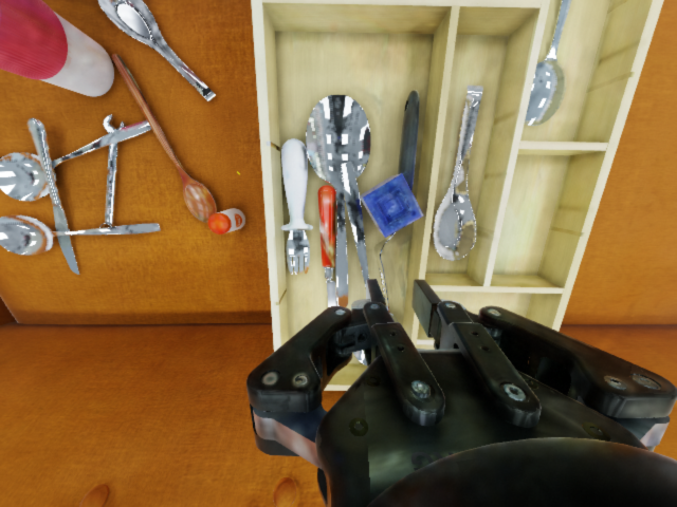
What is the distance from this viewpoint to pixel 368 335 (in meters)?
0.121

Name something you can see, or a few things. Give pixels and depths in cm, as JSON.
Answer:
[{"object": "large silver spoon", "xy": [340, 128], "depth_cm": 22.5}, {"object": "silver table knife", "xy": [41, 146], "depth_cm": 31.9}, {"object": "red handled utensil", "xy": [326, 214], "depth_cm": 24.2}]

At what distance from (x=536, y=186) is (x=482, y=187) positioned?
0.056 m

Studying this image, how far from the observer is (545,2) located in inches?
6.87

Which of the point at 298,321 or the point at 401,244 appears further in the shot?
the point at 298,321

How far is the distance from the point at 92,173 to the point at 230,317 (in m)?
0.297

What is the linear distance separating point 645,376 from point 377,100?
242 mm

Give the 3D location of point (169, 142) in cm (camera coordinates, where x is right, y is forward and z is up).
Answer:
(-24.2, 34.2, 16.0)

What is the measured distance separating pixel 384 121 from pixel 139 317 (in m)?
0.502

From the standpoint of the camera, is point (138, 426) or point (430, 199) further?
point (138, 426)

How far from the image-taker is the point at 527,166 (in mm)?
238

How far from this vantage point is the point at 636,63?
0.605ft

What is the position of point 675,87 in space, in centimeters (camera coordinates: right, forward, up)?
(46.1, 32.7, 22.8)

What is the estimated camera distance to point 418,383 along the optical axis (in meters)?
0.068

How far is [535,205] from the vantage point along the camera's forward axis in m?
0.248

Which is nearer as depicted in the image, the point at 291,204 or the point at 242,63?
the point at 291,204

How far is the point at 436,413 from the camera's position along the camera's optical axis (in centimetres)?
6.2

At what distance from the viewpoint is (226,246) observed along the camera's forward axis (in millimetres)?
381
